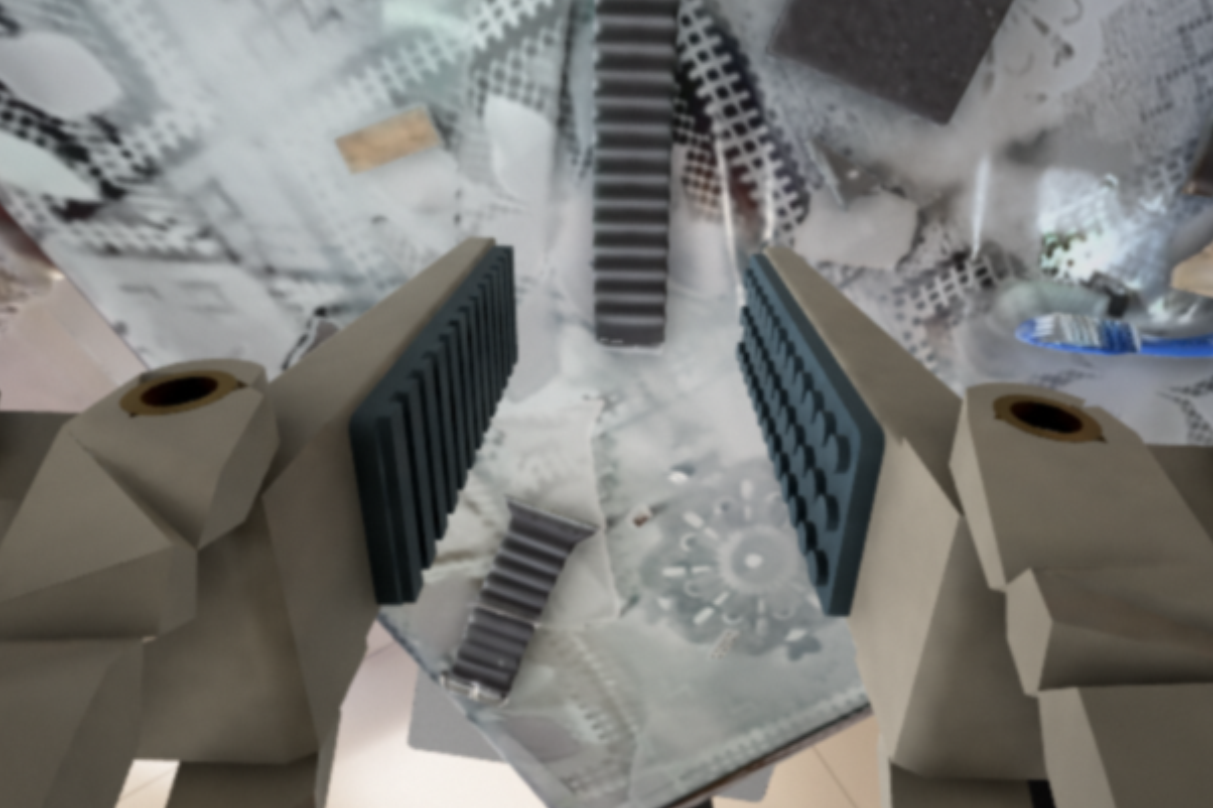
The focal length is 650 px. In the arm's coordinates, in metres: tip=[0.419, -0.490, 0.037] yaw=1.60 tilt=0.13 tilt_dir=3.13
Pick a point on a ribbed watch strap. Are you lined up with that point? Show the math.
Ribbed watch strap: at (504, 635)
Where the gripper would land: (630, 238)
Offset right in the image ≈ -0.041 m
Offset up in the image ≈ -0.145 m
Image right, in the arm's axes = (cos(yaw), sin(yaw)) = (cos(1.60), sin(1.60)) = (-0.029, 1.000)
Image up, in the arm's axes = (-sin(yaw), cos(yaw)) = (-1.000, -0.029)
Move = offset right · image right + offset up · image up = -0.041 · (-0.029, 1.000) + (-0.145) · (-1.000, -0.029) = (0.146, -0.037) m
New position = tip + move = (0.419, -0.490) + (0.146, -0.037) = (0.565, -0.527) m
Distance to move = √(0.146² + (-0.037)²) = 0.151 m
Lined up (within 0.02 m)? 0.151 ≥ 0.02, so no
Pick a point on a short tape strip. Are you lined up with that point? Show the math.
Short tape strip: at (373, 142)
Where the gripper would land: (630, 238)
Offset right in the image ≈ -0.077 m
Offset up in the image ≈ 0.026 m
Image right, in the arm's axes = (cos(yaw), sin(yaw)) = (cos(1.60), sin(1.60)) = (-0.029, 1.000)
Image up, in the arm's axes = (-sin(yaw), cos(yaw)) = (-1.000, -0.029)
Move = offset right · image right + offset up · image up = -0.077 · (-0.029, 1.000) + 0.026 · (-1.000, -0.029) = (-0.024, -0.078) m
New position = tip + move = (0.419, -0.490) + (-0.024, -0.078) = (0.395, -0.568) m
Distance to move = √((-0.024)² + (-0.078)²) = 0.082 m
Lined up (within 0.02 m)? 0.082 ≥ 0.02, so no
